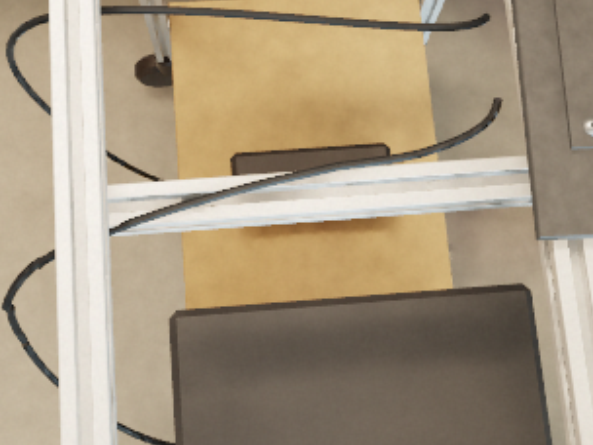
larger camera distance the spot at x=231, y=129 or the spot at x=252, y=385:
the spot at x=231, y=129
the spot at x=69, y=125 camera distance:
0.409 meters
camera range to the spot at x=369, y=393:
0.550 meters
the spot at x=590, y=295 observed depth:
0.397 meters
